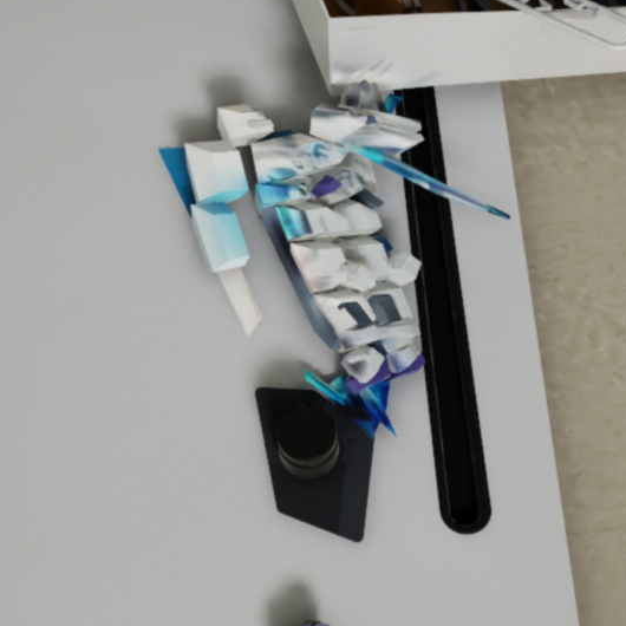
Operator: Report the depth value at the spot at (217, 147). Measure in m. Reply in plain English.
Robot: Close to 0.851 metres.
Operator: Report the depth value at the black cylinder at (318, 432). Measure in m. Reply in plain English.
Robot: Close to 0.784 metres.
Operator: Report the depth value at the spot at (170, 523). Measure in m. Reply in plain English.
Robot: Close to 0.804 metres.
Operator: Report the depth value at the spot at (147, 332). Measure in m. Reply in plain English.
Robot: Close to 0.843 metres.
